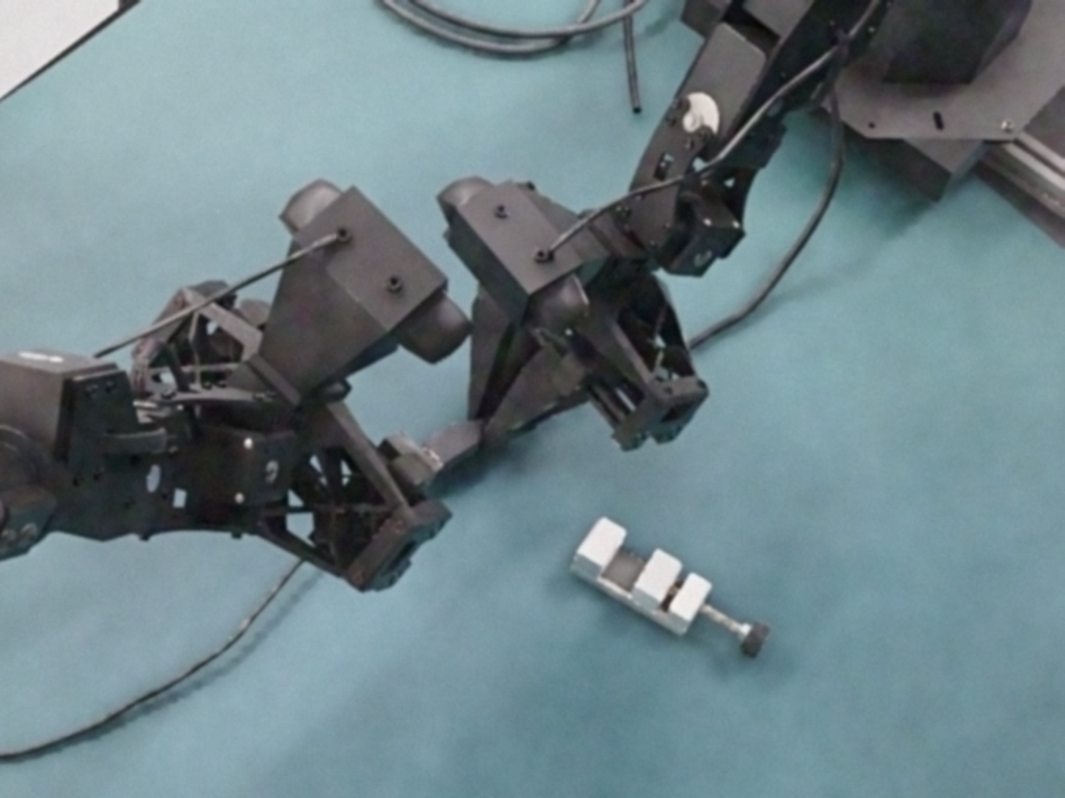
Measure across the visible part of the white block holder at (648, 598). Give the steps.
Real span ~ 10.2 cm
Edges: (584, 542), (761, 646)
Span in pixels = sqrt((761 - 584)**2 + (646 - 542)**2) = 205 px
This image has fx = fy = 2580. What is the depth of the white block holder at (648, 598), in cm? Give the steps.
Distance = focal length * real span / span in pixels = 2580 * 10.2 / 205 = 128.4 cm
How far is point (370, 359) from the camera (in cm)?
104.5
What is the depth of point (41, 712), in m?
1.221
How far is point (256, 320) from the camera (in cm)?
112.5
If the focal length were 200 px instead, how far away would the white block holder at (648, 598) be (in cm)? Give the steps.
Distance = focal length * real span / span in pixels = 200 * 10.2 / 205 = 10.0 cm
